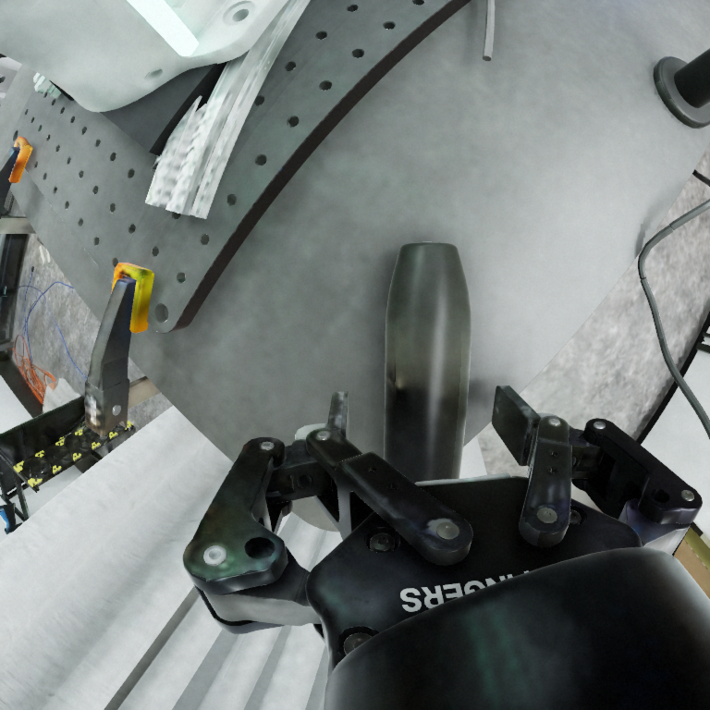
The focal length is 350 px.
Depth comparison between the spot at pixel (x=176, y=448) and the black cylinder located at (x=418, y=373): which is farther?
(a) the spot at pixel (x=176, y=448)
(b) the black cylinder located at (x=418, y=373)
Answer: (a)
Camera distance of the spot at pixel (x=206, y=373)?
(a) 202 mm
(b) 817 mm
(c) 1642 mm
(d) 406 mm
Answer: (a)
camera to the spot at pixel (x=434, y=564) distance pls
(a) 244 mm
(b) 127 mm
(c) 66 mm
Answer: (c)
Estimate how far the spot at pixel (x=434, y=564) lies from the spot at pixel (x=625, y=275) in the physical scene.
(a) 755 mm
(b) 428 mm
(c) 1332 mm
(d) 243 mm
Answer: (c)
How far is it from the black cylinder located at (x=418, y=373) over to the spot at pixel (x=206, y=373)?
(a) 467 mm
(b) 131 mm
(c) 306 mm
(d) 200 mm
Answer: (b)
